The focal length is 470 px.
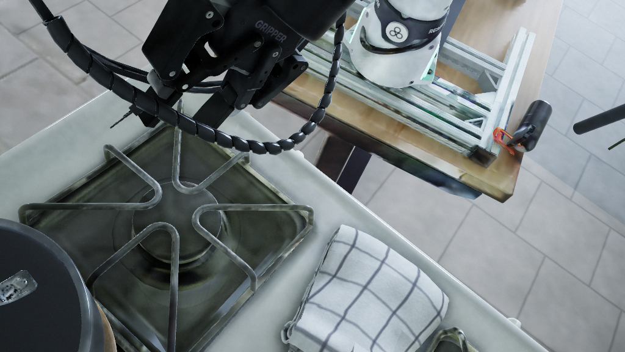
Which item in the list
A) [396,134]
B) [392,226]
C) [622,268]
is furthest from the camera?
[622,268]

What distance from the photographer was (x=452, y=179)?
881 mm

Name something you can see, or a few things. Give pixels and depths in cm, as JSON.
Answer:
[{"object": "grate", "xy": [209, 336], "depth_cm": 44.4}, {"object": "white checked tea towel", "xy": [378, 296], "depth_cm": 46.0}]

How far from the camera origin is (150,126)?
338 millimetres

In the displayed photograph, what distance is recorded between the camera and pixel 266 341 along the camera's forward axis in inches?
18.14

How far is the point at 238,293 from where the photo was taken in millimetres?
487

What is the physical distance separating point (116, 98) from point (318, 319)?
0.344 metres

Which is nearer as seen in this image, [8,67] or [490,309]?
[490,309]

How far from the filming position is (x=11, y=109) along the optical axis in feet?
5.059

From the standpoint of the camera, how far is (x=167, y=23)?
29.1cm

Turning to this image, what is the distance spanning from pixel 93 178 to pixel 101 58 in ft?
0.719

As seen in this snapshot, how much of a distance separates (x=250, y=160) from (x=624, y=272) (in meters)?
1.725

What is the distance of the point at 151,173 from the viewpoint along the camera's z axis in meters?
0.542

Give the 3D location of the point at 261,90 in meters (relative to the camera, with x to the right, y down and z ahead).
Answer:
(-0.044, -0.073, 0.408)

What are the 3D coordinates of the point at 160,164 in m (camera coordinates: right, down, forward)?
(-0.177, -0.014, 0.551)

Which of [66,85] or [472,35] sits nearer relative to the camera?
[472,35]

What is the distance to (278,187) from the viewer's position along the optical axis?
553 millimetres

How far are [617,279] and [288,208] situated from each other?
168.9 centimetres
